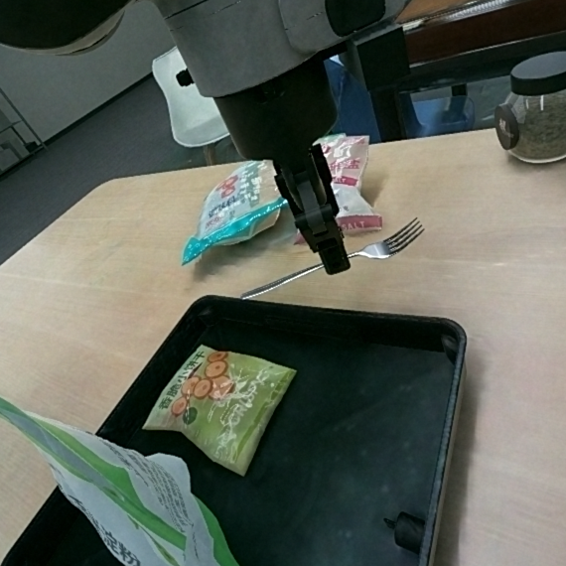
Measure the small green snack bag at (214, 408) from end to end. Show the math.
Actual size: about 8.3 cm
Endpoints: (196, 445), (242, 354)
Size in pixels = sqrt((242 - 196)^2 + (445 - 354)^2) = 102 px
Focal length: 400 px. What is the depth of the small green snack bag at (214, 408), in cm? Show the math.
Distance from the camera = focal length * actual size / size in pixels = 400 * 8.3 / 102 = 32.5 cm
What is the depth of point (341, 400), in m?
0.32
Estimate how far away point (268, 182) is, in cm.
54.9
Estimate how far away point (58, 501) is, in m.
0.32
